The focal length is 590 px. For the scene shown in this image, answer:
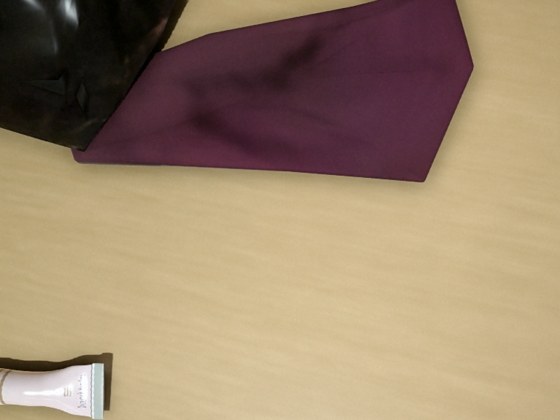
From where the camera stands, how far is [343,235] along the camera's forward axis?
0.888ft

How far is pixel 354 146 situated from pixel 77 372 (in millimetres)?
160

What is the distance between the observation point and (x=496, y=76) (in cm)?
27.2

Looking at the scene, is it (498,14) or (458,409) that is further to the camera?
(498,14)

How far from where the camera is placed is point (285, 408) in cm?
26.4

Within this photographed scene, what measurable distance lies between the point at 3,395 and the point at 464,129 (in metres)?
0.24

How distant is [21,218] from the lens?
0.956 ft

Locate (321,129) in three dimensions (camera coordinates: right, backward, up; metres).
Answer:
(0.019, -0.268, 0.036)

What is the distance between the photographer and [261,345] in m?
0.27

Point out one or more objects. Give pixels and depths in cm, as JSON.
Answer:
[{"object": "purple cloth", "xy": [377, 87], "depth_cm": 26.7}, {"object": "small white tube", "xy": [63, 385], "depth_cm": 26.5}]

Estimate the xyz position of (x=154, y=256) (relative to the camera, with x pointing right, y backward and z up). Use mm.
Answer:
(-59, -280, -22)

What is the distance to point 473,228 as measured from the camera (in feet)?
0.87

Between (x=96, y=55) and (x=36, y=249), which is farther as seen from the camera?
(x=36, y=249)

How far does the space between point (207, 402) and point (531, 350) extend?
14.4 centimetres

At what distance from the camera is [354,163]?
0.27 meters

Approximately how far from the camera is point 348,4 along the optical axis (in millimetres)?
285

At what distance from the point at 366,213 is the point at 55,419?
17.3 centimetres

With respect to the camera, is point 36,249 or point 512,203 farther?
point 36,249
